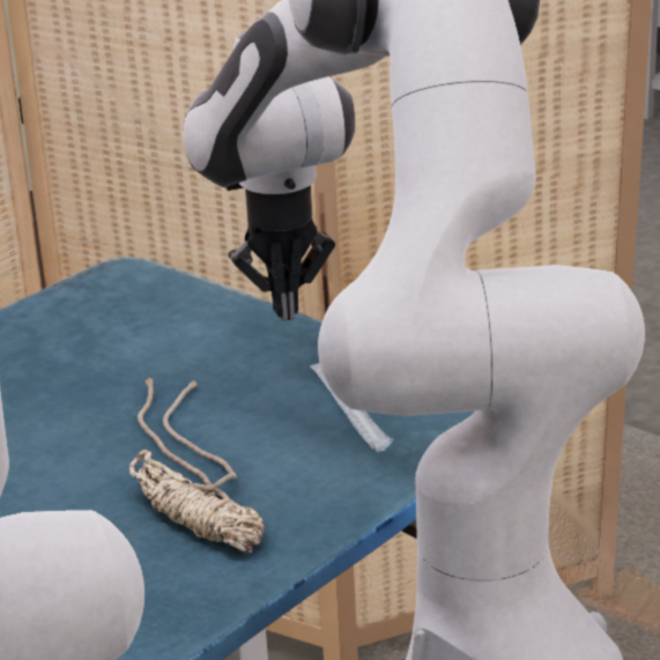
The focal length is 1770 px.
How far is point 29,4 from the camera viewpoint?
248.5cm

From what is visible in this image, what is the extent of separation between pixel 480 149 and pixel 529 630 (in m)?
0.396

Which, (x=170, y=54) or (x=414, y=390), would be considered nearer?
(x=414, y=390)

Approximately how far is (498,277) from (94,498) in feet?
2.158

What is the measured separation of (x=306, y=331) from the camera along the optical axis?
2.178 metres

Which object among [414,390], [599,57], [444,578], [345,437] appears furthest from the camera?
[599,57]

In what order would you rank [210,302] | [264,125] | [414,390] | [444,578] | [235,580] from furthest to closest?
[210,302] → [264,125] → [235,580] → [444,578] → [414,390]

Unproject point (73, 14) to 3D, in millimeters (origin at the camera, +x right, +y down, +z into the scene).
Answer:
(-354, -435, 2454)

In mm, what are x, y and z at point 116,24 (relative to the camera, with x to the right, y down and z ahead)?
(-292, -416, 2425)

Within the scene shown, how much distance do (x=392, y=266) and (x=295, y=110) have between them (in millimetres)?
520

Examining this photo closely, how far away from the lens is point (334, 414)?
1.994 m

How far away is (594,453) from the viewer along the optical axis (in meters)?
2.763

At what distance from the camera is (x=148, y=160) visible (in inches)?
98.45

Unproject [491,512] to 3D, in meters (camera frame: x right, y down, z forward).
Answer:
(0.129, 0.146, 1.406)

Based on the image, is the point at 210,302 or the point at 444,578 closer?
the point at 444,578

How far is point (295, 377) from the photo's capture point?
207.5cm

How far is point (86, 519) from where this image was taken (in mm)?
1106

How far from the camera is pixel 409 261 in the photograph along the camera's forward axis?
1.355 meters

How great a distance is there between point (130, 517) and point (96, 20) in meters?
0.877

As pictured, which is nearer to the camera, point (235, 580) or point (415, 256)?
point (415, 256)

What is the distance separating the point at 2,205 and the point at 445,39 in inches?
53.30

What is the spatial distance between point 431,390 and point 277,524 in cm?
49.4

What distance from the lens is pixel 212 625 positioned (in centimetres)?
165.6
